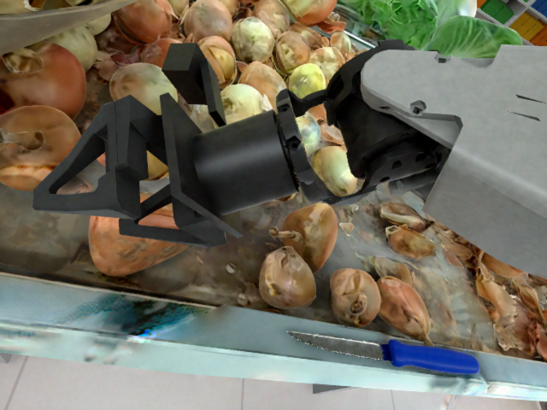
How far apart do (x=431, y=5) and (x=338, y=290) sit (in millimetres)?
770

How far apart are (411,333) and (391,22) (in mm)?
737

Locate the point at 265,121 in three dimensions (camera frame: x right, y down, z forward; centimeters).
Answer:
(-0.5, -5.0, 20.3)

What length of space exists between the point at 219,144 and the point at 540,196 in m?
0.160

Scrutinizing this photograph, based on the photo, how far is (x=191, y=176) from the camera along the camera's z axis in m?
0.193

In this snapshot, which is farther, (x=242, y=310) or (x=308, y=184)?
(x=242, y=310)

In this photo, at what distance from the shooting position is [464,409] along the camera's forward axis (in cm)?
138.7

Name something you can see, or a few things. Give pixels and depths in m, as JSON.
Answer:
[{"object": "blue handled knife", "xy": [427, 360], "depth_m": 0.400}, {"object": "onion", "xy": [291, 273], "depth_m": 0.396}]

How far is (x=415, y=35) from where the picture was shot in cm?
82.1

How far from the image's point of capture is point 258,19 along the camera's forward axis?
64.8 cm

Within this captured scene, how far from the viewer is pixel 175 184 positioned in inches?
6.92

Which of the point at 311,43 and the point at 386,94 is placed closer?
the point at 386,94

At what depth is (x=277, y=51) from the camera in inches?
26.77

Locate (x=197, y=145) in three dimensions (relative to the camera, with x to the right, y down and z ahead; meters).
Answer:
(-0.047, -0.037, 0.209)

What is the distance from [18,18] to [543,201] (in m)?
0.302

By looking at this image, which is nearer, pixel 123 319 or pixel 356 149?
pixel 356 149

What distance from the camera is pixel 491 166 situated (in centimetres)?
14.6

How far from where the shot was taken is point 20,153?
332mm
